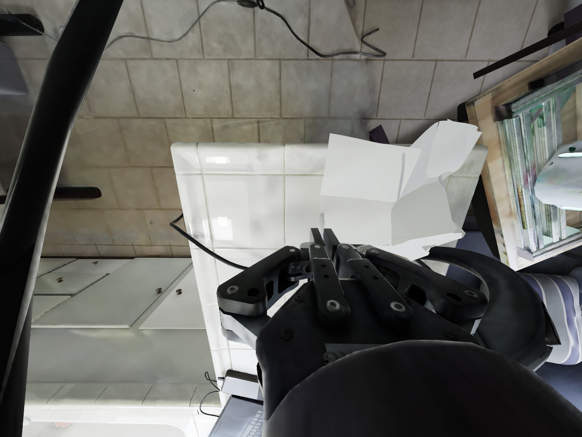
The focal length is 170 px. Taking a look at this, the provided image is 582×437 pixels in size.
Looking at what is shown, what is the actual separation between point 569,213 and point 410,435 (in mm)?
1018

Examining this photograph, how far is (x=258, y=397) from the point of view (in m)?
0.508

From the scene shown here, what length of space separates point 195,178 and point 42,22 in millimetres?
1720

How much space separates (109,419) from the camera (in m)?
0.582

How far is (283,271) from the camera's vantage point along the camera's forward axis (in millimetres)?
119

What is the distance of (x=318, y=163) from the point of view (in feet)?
1.031

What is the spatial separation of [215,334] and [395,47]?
5.289ft

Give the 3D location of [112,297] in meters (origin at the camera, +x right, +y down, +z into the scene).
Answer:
(-1.009, 0.447, 0.975)

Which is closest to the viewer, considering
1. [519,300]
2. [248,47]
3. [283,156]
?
[519,300]

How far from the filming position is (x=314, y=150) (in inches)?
11.97

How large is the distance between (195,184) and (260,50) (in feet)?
3.731

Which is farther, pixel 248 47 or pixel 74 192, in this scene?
pixel 74 192

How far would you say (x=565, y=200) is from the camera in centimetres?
44.2

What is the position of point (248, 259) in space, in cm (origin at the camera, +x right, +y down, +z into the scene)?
(-9.4, 9.0, 38.0)

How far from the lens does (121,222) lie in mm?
1354

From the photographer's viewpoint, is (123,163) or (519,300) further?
(123,163)

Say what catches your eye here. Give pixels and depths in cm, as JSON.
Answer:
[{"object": "white paper sheet", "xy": [413, 217], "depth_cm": 17.2}, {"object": "kettle stand cable", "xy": [200, 245], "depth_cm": 34.2}]

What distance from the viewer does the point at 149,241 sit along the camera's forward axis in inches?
55.21
